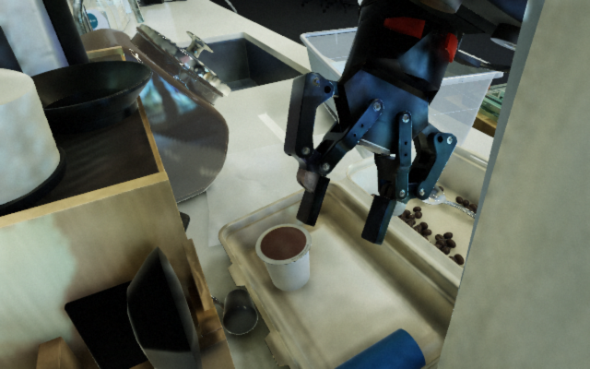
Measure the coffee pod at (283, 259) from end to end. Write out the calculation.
Physical size: about 6.0 cm
Endpoints: (283, 224), (283, 290)
Size in the image = 290 - 224 = 66 px
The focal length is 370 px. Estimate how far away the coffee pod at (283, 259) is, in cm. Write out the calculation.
Distance = focal length * physical size / size in the image = 370 * 6.0 / 66 = 33.6 cm
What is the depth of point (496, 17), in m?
0.220
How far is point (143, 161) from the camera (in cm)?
17.0
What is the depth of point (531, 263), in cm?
9.4
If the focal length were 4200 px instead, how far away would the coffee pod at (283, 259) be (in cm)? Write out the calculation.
Distance = focal length * physical size / size in the image = 4200 * 6.0 / 66 = 381.8 cm
